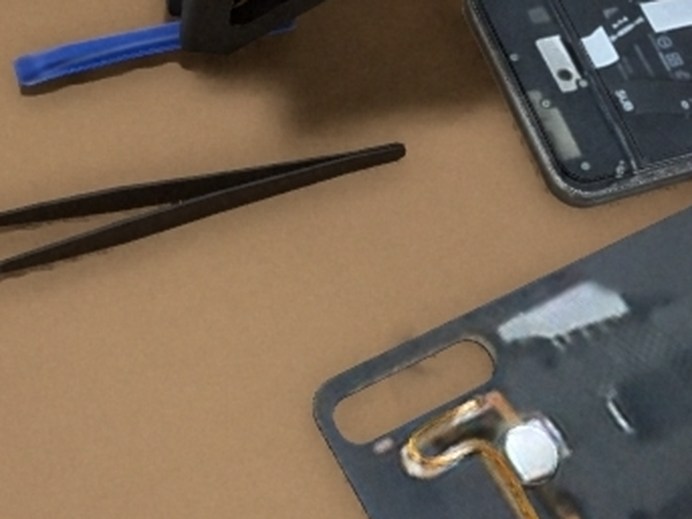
Please report the distance between the lens and the spot at pixel (452, 479). (in millimeters)

252 millimeters.

Find the distance between the dark metal tweezers at (233, 186) and the camera. (in millimeters)

I'd say 280 millimeters.

I need to know if the spot at pixel (378, 148) is closer than 630 millimeters to the camera.

Yes.

